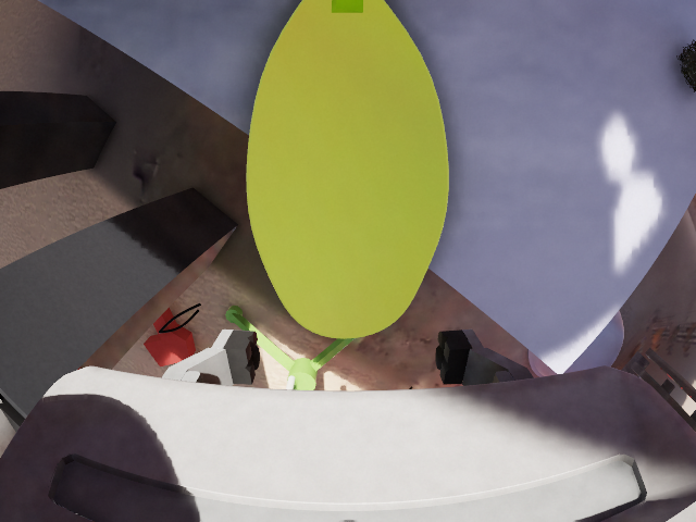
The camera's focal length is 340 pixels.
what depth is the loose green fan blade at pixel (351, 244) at Estimated at 15.4 centimetres.
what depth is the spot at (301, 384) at Estimated at 72.4 centimetres.
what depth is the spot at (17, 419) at Estimated at 15.6 centimetres.
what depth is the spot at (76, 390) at Estimated at 7.7 centimetres.
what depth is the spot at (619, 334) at Estimated at 72.4 centimetres.
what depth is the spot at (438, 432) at Estimated at 7.4 centimetres.
